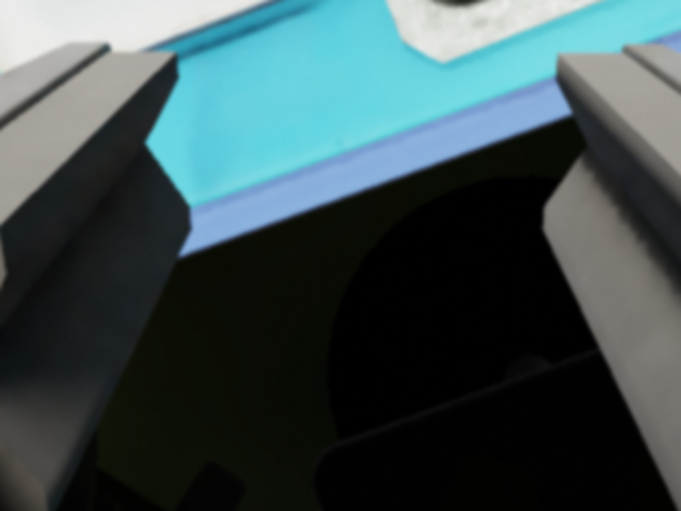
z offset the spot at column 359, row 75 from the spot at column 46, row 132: 0.124 m
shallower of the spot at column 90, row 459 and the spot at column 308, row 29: the spot at column 308, row 29
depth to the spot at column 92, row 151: 0.073 m
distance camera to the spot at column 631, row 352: 0.075 m
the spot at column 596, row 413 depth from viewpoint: 0.489 m
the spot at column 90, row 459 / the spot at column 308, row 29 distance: 0.283 m
